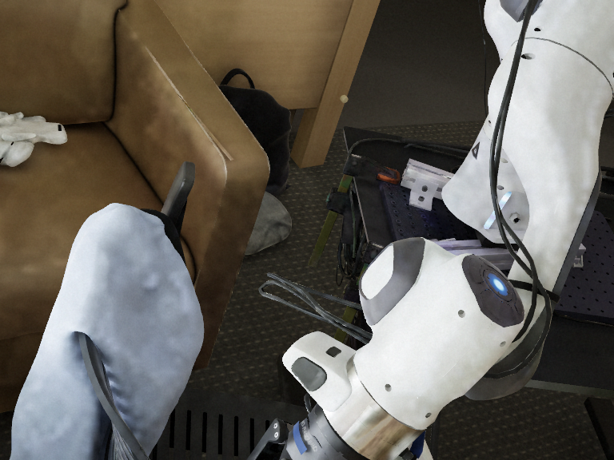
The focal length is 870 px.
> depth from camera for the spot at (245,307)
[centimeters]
229
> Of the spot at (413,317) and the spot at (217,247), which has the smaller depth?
spot at (413,317)
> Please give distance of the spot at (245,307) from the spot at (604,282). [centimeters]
104
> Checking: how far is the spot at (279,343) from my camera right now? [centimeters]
223
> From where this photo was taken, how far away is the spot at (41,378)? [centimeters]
106
